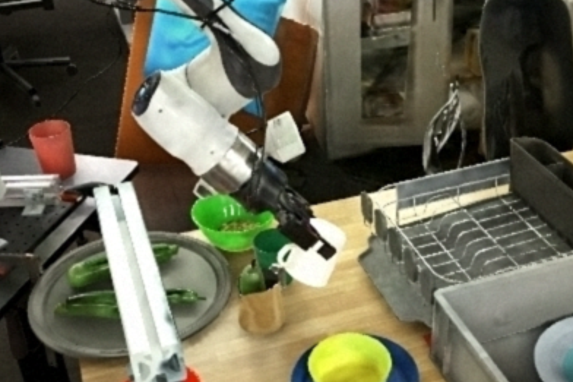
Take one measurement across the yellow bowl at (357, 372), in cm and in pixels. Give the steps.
Real span ≈ 11.6 cm
Opposite edges: (309, 371), (390, 371)
Apparent span = 390 - 309 = 81 px
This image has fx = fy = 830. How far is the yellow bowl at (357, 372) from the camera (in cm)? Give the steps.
Depth = focal length · real span / apparent span = 830 · 11.6 / 81 = 118.9 cm
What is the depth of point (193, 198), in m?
3.116
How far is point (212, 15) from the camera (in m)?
1.107
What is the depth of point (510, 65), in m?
2.193
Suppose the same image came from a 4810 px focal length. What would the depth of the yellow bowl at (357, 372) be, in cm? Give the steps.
Depth = focal length · real span / apparent span = 4810 · 11.6 / 81 = 688.8 cm
